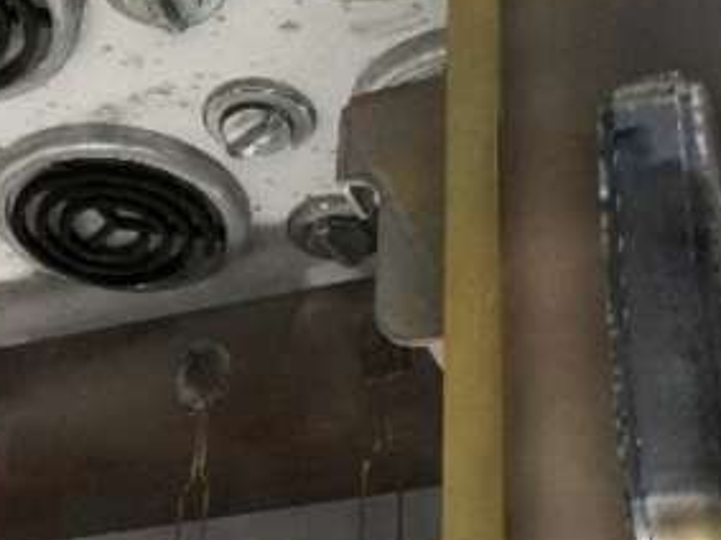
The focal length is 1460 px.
Find the depth of the stove knob at pixel column 327, row 233.
(a) 517 millimeters
(b) 746 millimeters
b
I need the actual distance from the stove knob at pixel column 327, row 233 to the spot at pixel column 291, row 416, not the on-screen one.
(a) 104 millimeters
(b) 152 millimeters
a
depth from camera for the spot at pixel column 291, row 416
(a) 780 millimeters
(b) 419 millimeters
a
Check whether the spot at pixel column 245, row 115 lies at a greater depth than the spot at pixel column 597, row 64.
(a) No
(b) Yes
b
Can you see whether the spot at pixel column 253, row 452 or the spot at pixel column 475, row 8 is farther from the camera?
(a) the spot at pixel column 253, row 452
(b) the spot at pixel column 475, row 8
a
